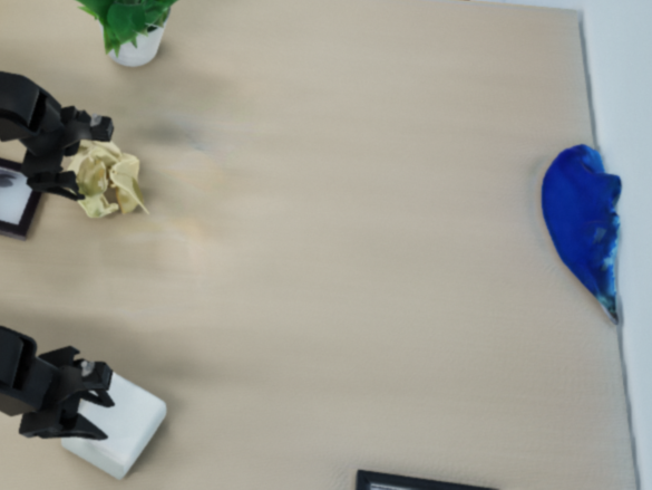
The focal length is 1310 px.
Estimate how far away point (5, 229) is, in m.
1.805
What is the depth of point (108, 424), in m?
1.625
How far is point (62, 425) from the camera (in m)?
1.516
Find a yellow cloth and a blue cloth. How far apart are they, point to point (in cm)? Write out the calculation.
Yellow cloth: at (89, 157), depth ~ 176.8 cm
Blue cloth: at (591, 239), depth ~ 185.1 cm
Difference across the image ~ 70.9 cm
Depth difference = 185.1 - 176.8 = 8.3 cm
Total distance = sqrt(difference across the image**2 + depth difference**2) = sqrt(70.9**2 + 8.3**2) = 71.4 cm
